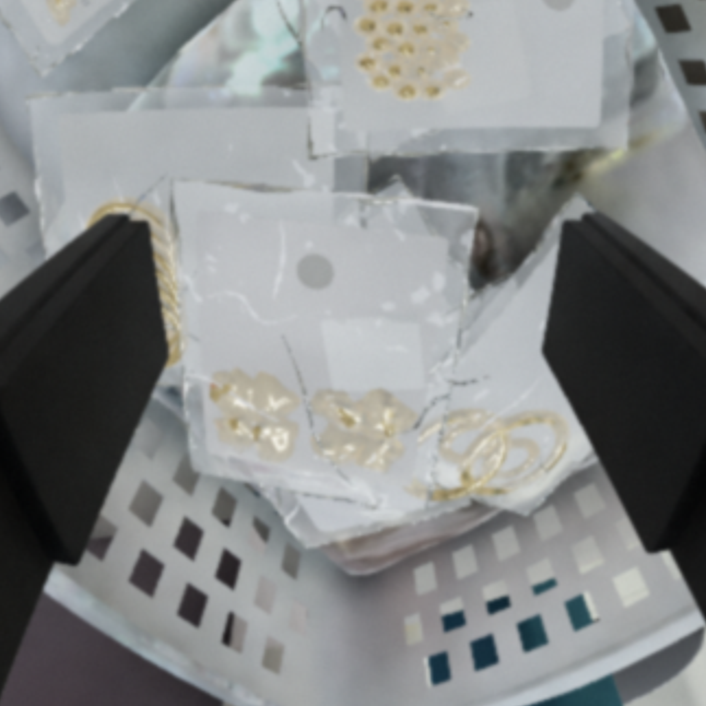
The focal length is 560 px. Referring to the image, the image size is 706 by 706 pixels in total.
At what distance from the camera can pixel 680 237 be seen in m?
0.107

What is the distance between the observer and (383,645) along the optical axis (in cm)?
15.3

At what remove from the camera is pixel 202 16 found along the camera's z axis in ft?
0.334

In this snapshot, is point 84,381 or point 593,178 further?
point 593,178

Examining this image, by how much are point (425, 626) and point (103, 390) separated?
129 millimetres

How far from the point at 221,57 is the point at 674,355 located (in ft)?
0.281

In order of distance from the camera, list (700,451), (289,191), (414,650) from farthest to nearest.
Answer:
1. (414,650)
2. (289,191)
3. (700,451)

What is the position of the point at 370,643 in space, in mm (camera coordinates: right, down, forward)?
(5, 89, 154)

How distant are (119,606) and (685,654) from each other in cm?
125.4

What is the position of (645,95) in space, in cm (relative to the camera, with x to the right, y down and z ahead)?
(5.9, -4.9, 9.2)

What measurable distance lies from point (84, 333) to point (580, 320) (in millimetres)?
59

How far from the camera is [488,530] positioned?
0.518 ft

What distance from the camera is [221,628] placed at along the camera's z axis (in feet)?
0.406

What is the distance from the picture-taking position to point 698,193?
0.336 ft

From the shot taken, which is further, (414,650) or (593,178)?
(414,650)

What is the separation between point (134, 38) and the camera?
103mm

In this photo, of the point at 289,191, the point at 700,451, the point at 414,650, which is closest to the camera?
the point at 700,451

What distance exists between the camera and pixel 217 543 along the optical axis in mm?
134

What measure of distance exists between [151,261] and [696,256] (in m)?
0.116

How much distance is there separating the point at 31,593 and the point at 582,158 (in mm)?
110

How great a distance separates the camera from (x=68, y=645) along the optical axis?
152 millimetres

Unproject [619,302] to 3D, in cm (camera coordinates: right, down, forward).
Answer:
(3.0, -0.5, 5.7)
